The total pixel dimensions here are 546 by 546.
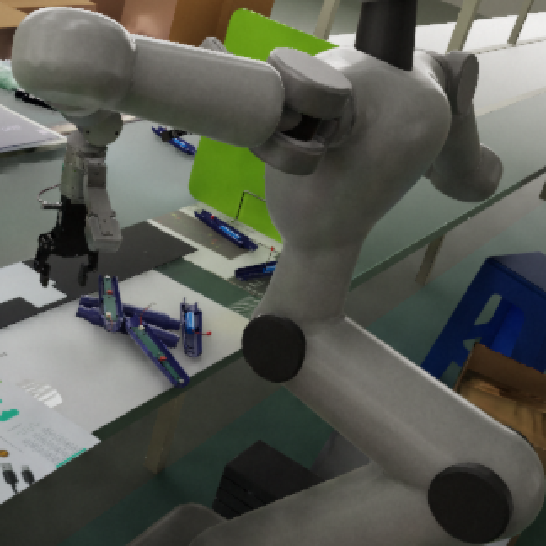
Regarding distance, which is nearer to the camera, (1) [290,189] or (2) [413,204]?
(1) [290,189]

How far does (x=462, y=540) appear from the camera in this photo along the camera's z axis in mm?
1386

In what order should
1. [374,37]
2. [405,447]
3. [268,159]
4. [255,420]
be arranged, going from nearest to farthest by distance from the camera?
[268,159]
[374,37]
[405,447]
[255,420]

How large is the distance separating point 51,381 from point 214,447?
4.284ft

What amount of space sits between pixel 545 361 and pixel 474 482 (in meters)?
1.81

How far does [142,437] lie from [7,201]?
3.014 feet

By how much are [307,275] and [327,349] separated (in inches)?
4.40

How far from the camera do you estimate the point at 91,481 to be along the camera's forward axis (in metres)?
2.37

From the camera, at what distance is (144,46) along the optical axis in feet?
3.37

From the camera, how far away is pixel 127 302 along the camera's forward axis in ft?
5.40

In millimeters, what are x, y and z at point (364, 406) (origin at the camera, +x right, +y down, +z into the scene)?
(128, 188, 1419)

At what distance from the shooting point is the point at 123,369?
4.784 ft

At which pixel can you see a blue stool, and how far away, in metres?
(528, 285), 3.050 metres

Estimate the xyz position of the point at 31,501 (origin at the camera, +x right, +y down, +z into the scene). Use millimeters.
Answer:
(-553, 522, 2243)

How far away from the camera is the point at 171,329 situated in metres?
1.61

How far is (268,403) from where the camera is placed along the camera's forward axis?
2.90 metres

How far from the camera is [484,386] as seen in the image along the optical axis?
8.394 feet

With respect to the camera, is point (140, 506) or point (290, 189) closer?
point (290, 189)
